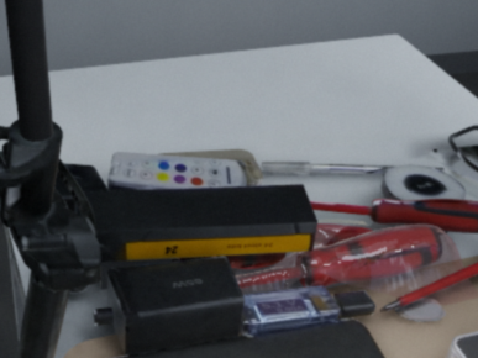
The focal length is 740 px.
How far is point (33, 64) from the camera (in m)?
0.280
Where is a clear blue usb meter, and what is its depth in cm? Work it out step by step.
Position in the image: (280, 303)
Endpoints: (302, 287), (308, 324)
Size in pixels = √((308 − 302)² + (324 − 287)²) = 37 px
True size ≈ 2.4 cm
Depth = focal length × true size / size in pixels = 740 × 2.4 / 37 = 48.0 cm
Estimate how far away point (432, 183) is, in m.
0.541
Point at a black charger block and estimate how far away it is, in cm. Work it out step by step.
Position in the image: (178, 305)
Endpoints: (94, 315), (240, 291)
Size in pixels = √((240 − 94)² + (315 − 291)²) = 148 px
True size ≈ 8.4 cm
Depth = focal length × true size / size in pixels = 740 × 8.4 / 148 = 42.0 cm
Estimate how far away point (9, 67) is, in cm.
188.3
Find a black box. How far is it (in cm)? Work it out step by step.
Position in the image: (183, 233)
Endpoints: (199, 187), (202, 256)
Size in pixels = √((202 − 199)² + (256 − 187)²) = 69 px
True size ≈ 4.5 cm
Depth = focal length × true size / size in pixels = 740 × 4.5 / 69 = 48.3 cm
